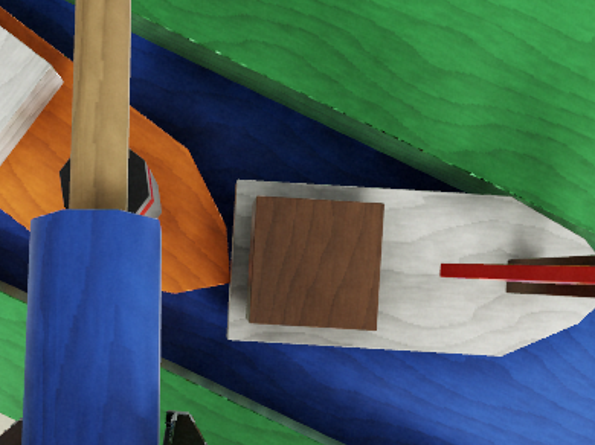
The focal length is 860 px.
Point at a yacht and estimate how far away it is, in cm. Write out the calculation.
Position in the image: (374, 264)
Opposite edges: (459, 353), (469, 193)
Apparent size = sqrt((469 - 459)**2 + (353 - 193)**2) = 160 px
Real size ~ 3.8 cm
Depth = focal length * real size / apparent size = 860 * 3.8 / 160 = 20.4 cm
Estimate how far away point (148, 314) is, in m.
0.116
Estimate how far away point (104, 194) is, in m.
0.120
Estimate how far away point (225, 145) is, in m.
0.220
